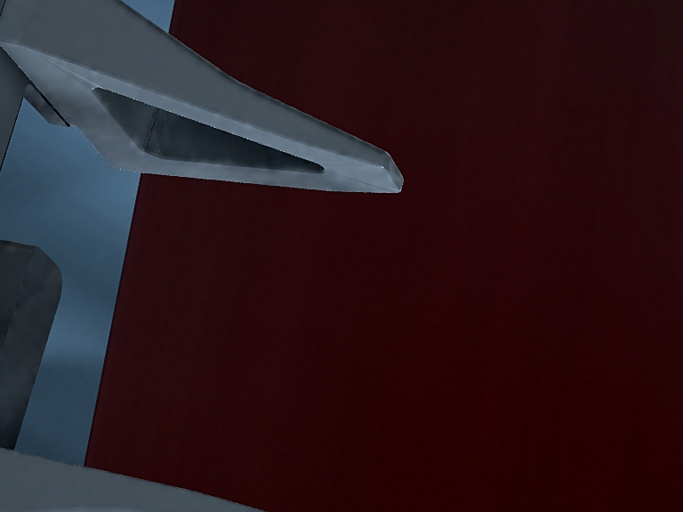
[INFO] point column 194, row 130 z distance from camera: 56.6cm
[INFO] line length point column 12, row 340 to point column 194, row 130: 5.7cm
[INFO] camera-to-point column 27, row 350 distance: 56.6cm
